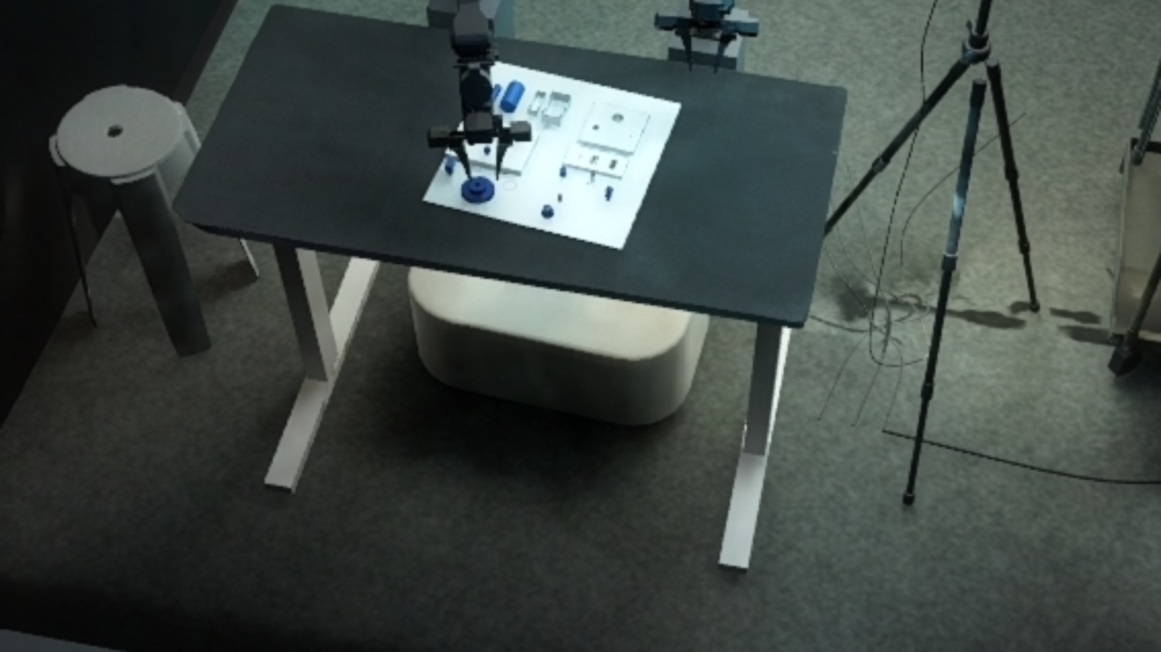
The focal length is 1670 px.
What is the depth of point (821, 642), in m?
3.512
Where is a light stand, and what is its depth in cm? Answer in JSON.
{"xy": [973, 44], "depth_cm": 313.8}
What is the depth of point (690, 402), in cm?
386.8
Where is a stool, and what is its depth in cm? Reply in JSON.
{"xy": [148, 142], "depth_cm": 356.4}
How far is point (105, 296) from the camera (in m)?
4.021
